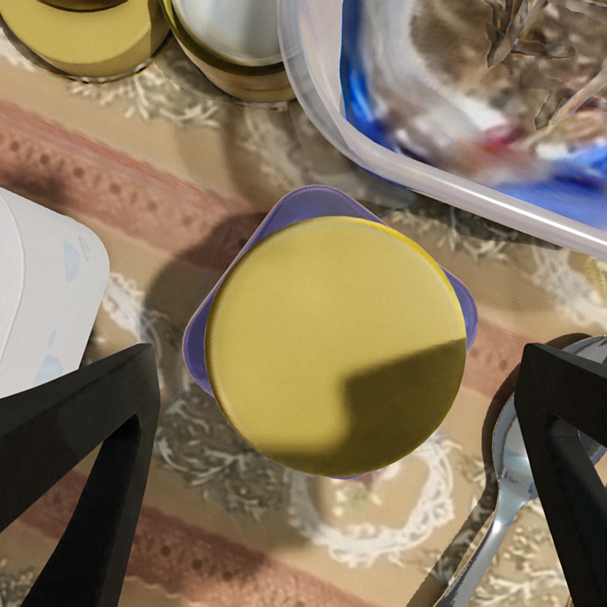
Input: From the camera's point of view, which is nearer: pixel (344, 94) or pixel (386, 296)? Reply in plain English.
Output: Between pixel (344, 94) and pixel (386, 296), the one more in the foreground is pixel (386, 296).
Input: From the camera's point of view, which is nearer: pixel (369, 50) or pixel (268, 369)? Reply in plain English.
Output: Between pixel (369, 50) and pixel (268, 369), the one more in the foreground is pixel (268, 369).
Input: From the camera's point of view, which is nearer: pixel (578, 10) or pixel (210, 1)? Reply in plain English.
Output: Between pixel (578, 10) and pixel (210, 1), the one more in the foreground is pixel (578, 10).
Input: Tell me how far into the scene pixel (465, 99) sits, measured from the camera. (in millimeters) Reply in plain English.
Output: Pixel (465, 99) lies at roughly 172 millimeters from the camera.
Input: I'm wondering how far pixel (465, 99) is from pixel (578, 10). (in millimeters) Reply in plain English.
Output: Going straight from pixel (578, 10) to pixel (465, 99) covers 35 millimeters.
